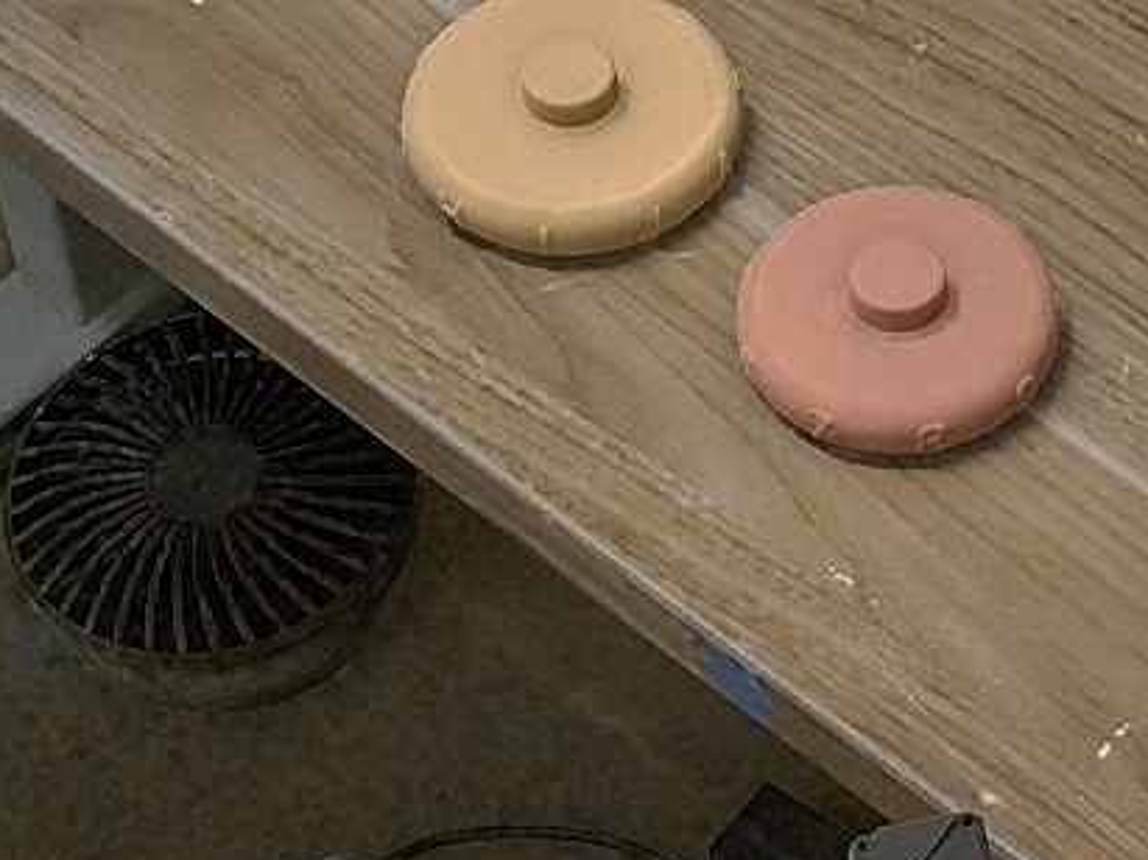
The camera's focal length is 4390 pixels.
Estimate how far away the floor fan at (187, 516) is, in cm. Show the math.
True size ≈ 20.9 cm
Endpoints: (41, 407), (362, 648)
Size in pixels = √((362 − 41)² + (648 − 407)²) = 401 px
Depth = focal length × true size / size in pixels = 4390 × 20.9 / 401 = 228.8 cm
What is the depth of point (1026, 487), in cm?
114.5
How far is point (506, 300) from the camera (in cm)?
118.6
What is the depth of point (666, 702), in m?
2.17
